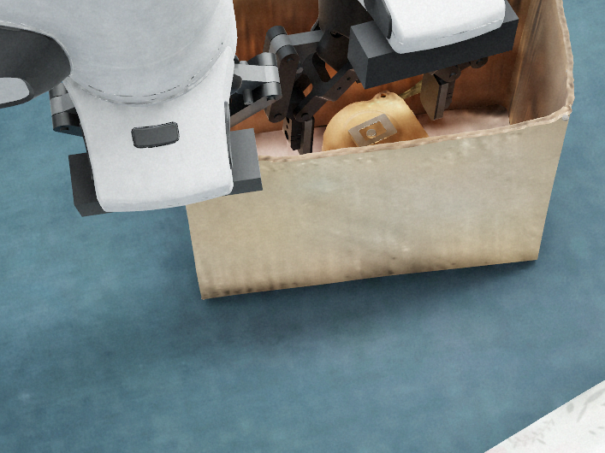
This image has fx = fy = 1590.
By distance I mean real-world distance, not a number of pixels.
Report the point-to-point distance between the spot at (205,131) and the spot at (433,49). Tell me briefly.

Roughly 182 millimetres in a straight line.

Report the point-to-point distance between the spot at (484,106) and the spot at (523,9). Tell me briefly.

Roughly 103 millimetres in a straight line.

Report the point-to-point distance between the spot at (379,254) and the spot at (358,176). Tell me briefly.

Roughly 95 millimetres in a straight line.

Given the spot at (205,131) and the spot at (358,176), return the one farther from the camera. Answer in a sentence.

My answer is the spot at (358,176).

Pick the nearer of the spot at (36,60) and the spot at (379,254). Tell me briefly.

The spot at (36,60), I think.

